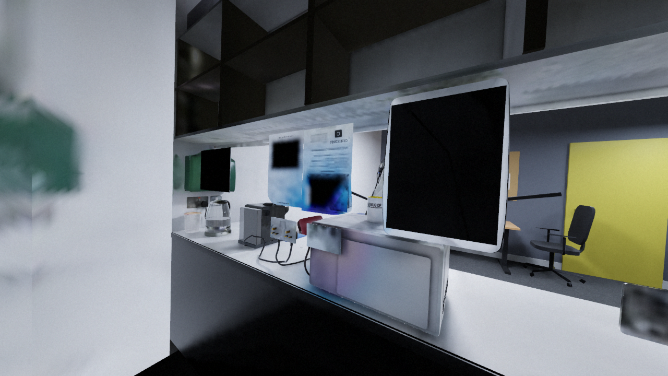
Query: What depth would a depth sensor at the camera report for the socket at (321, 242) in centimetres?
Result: Approximately 67.5 centimeters.
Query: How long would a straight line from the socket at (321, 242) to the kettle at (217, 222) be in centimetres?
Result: Approximately 100.9 centimeters.
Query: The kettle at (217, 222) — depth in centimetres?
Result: Approximately 133.8 centimeters.
